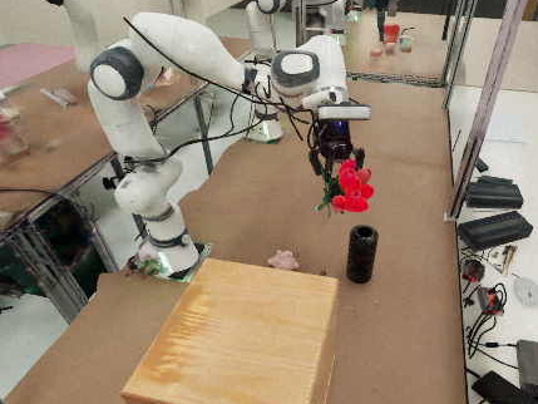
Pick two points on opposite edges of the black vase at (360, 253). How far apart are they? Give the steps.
Physical size ≈ 21.0 cm
Endpoints: (357, 283), (365, 224)
Size in the image = √((365 - 357)² + (283 - 224)²) = 60 px
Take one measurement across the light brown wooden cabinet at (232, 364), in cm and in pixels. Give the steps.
Physical size ≈ 40.8 cm
Endpoints: (149, 347), (329, 384)
Size in the image = √((329 - 149)² + (384 - 347)²) = 184 px
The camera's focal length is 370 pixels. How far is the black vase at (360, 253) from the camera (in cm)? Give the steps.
Depth = focal length · physical size / size in the image = 370 · 21.0 / 60 = 129.5 cm
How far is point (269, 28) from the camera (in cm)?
172.0
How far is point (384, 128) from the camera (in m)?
2.188
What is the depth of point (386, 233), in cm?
148.5
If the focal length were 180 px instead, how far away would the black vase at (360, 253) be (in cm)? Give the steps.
Depth = focal length · physical size / size in the image = 180 · 21.0 / 60 = 63.0 cm
